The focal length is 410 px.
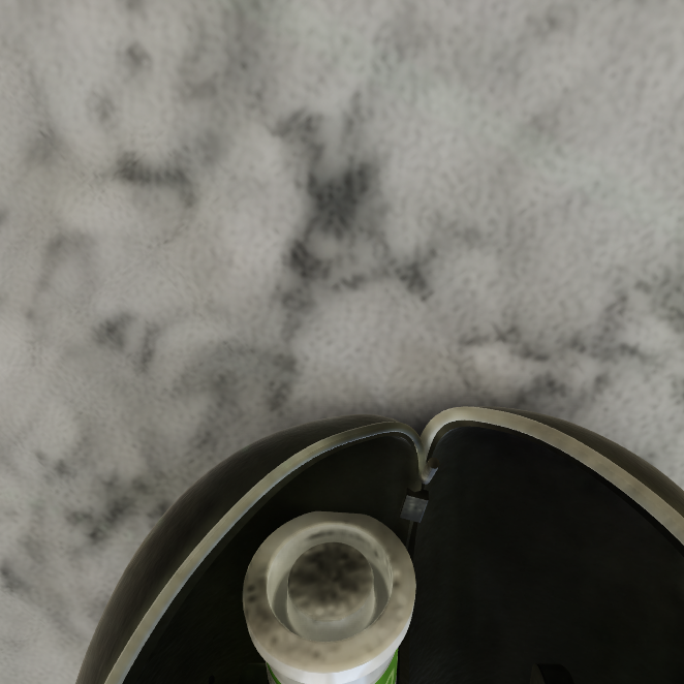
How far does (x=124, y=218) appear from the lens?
0.290ft

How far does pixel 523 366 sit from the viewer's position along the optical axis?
0.095 meters

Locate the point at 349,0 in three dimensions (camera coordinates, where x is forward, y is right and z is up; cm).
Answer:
(7.4, 0.2, 6.4)

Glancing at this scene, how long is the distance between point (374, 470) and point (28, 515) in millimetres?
94

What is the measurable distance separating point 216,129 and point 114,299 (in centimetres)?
4.4

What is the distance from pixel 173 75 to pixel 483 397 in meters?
0.095

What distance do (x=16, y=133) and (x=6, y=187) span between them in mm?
11

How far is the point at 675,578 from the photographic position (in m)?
0.081

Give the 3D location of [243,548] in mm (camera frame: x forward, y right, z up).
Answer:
(100, -23, -48)

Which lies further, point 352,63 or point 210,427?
point 210,427

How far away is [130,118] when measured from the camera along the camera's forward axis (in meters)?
0.082

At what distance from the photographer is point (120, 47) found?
0.256 ft

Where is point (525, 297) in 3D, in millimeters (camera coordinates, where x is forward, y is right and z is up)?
(90, 41, 10)

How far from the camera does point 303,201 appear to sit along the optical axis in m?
0.086

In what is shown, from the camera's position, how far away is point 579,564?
9.6 centimetres

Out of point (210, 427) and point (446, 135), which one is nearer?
point (446, 135)

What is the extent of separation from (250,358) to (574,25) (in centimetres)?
9.4

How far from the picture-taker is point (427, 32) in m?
0.075

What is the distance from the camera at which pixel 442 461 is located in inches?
3.74

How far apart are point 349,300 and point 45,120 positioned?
7.1 centimetres
